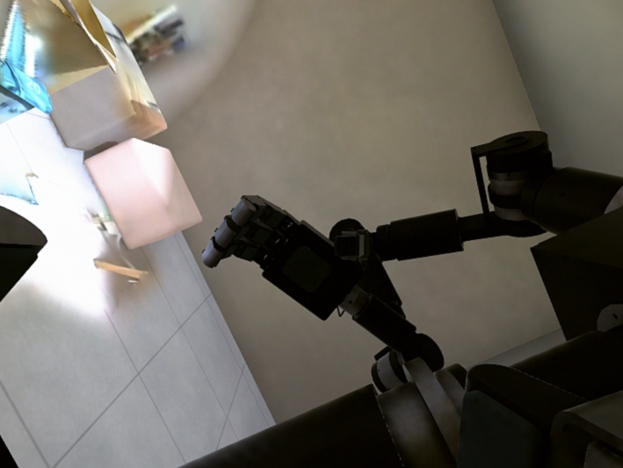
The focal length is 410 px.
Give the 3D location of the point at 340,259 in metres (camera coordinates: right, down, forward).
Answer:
(0.042, 0.038, 0.599)

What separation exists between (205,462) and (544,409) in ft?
0.95

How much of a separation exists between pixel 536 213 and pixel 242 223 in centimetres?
44.2

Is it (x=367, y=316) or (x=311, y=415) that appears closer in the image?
(x=311, y=415)

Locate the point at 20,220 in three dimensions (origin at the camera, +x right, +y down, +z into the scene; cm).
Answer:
(-6.7, -0.3, 9.2)

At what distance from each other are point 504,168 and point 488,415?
2.130ft

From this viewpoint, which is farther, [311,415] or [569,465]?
[311,415]

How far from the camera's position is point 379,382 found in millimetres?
667

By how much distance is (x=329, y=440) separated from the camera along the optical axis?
0.27m

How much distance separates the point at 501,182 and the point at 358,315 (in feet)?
1.06

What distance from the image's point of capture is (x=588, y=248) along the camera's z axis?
0.36 m

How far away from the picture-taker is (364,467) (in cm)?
24.7

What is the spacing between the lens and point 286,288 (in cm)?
61.0

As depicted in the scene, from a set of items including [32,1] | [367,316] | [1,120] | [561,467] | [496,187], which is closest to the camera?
[561,467]

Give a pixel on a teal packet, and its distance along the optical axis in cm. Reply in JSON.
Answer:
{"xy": [10, 74], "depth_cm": 89.3}

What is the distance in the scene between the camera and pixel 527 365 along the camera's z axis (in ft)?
0.97

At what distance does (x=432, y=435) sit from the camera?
256 millimetres

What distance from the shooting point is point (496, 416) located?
85mm
